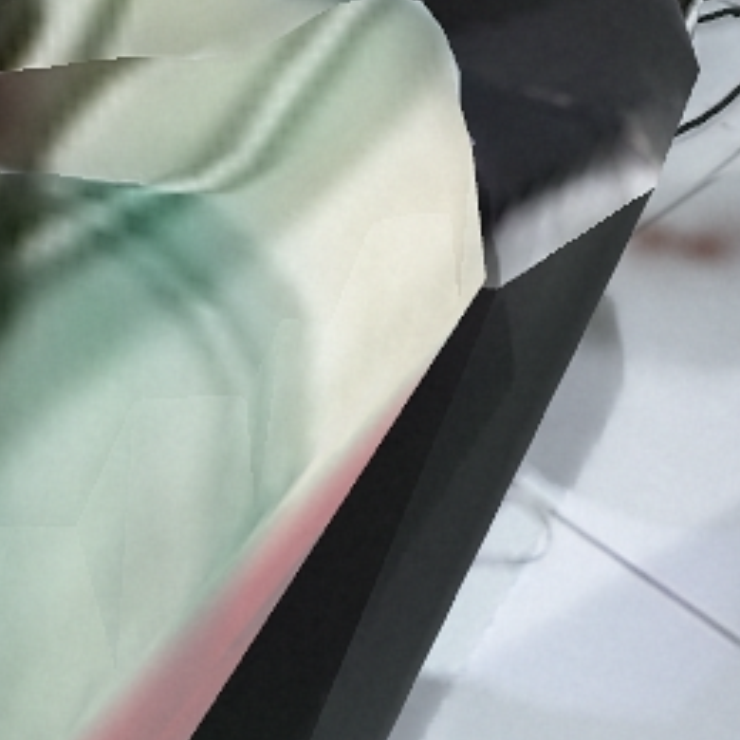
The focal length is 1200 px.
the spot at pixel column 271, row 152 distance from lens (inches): 6
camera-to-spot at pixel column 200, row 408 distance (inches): 5
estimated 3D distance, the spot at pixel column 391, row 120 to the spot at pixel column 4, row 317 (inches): 2
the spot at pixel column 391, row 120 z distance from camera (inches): 6
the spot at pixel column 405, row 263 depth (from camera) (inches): 6
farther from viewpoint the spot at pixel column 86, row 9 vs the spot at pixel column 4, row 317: spot at pixel column 86, row 9
